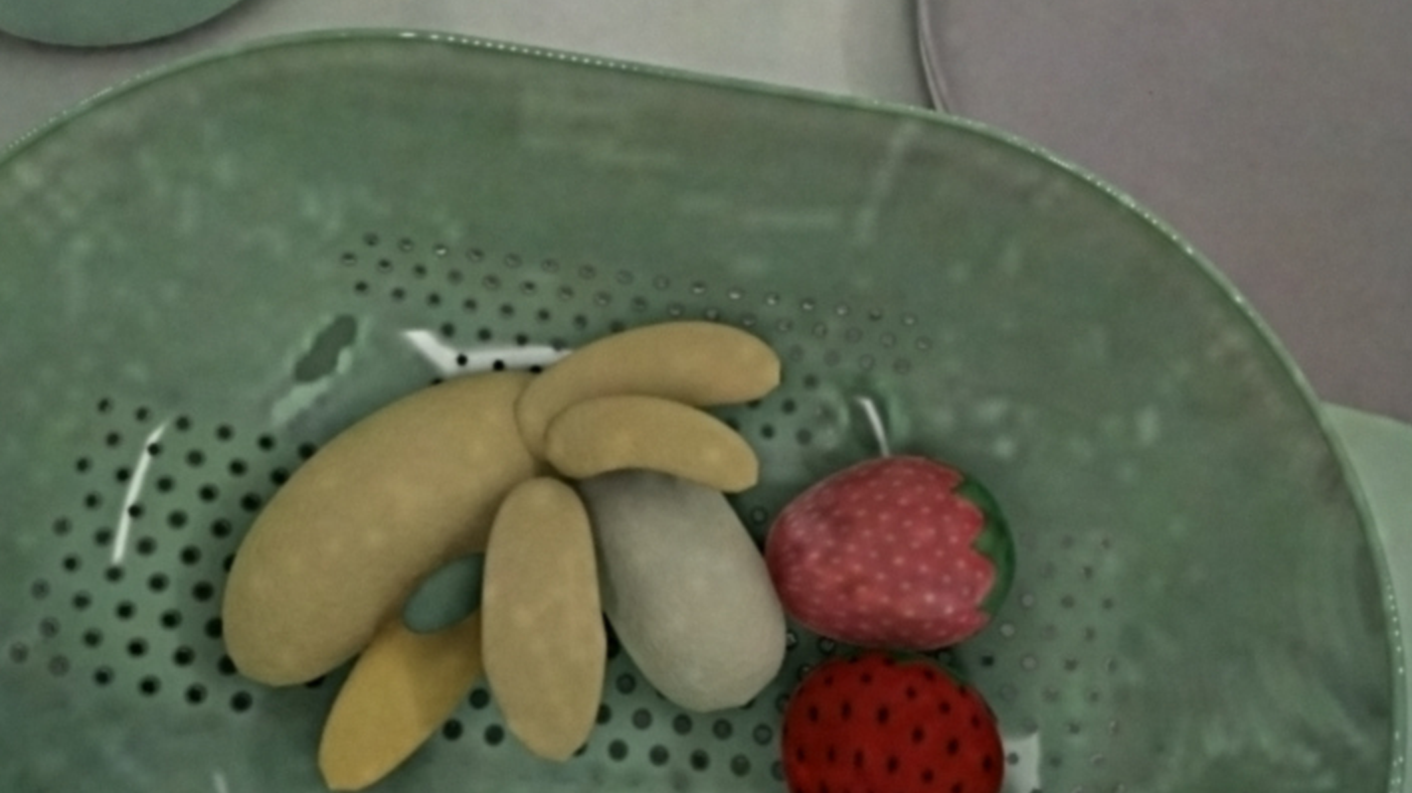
Could you work out the distance between the peeled banana @ (498, 472) and the pink strawberry @ (856, 539)?
Answer:
Around 3.0in
Grasp planning: width of the pink strawberry?
Answer:
Around 2.1in
Work out how far the peeled banana is from the camera's viewpoint.
Answer:
Around 10.0in
